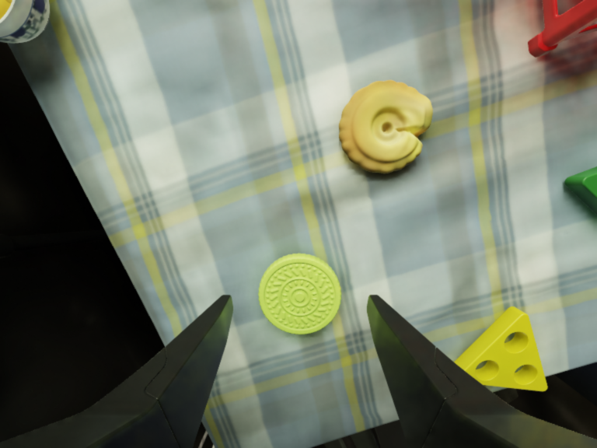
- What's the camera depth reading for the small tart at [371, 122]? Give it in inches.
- 4.1 in
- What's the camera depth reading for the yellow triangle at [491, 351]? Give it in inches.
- 4.9 in
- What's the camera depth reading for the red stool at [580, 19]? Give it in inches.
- 3.4 in
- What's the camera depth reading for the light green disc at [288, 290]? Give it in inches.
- 4.7 in
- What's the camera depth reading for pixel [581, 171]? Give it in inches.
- 4.5 in
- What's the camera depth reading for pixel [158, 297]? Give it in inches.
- 5.0 in
